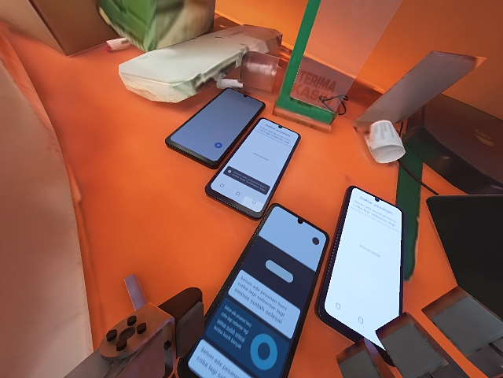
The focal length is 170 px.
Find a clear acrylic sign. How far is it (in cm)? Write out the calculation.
Position in the image: (331, 59)
Edge pixels: (294, 43), (363, 66)
Span in the image = sqrt((363 - 294)^2 + (66 - 43)^2) = 73 px
Real span: about 9.7 cm
Depth = focal length * real span / span in the image = 170 * 9.7 / 73 = 22.6 cm
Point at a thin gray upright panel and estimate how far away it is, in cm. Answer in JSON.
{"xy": [426, 87], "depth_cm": 25.6}
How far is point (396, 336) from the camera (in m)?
0.100
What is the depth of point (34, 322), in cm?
10.7
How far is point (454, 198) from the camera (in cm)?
21.3
